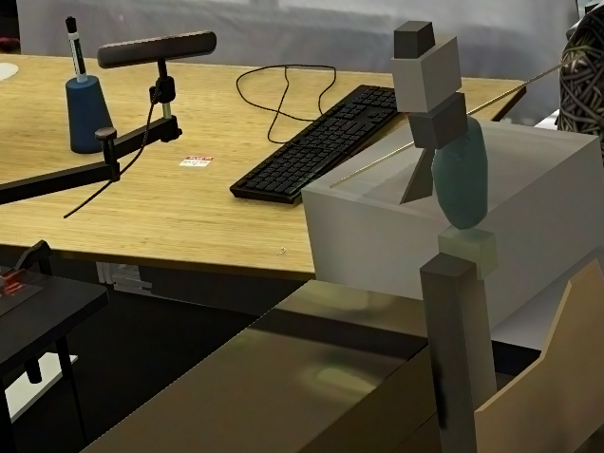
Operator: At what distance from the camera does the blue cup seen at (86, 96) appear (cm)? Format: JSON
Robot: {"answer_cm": 453}
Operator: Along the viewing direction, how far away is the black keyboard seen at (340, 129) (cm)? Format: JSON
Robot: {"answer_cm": 444}
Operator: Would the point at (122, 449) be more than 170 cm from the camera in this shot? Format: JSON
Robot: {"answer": true}
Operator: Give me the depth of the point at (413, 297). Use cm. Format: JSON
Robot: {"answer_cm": 350}
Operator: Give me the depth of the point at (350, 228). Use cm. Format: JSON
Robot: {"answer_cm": 351}
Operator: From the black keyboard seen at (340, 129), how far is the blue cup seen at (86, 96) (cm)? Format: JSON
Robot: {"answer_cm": 46}
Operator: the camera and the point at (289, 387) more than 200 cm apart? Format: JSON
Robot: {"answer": true}
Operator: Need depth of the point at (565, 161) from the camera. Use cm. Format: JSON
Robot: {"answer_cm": 355}
